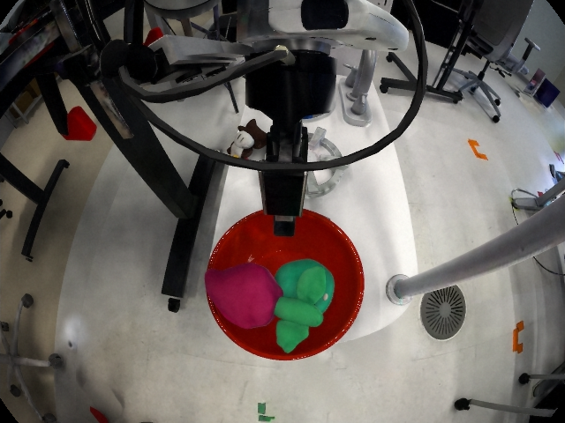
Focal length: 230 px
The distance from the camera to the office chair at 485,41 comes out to 74.6 cm.
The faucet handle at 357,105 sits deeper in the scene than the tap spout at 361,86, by 6.7 cm.
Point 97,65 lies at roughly 15.0 cm from the camera.
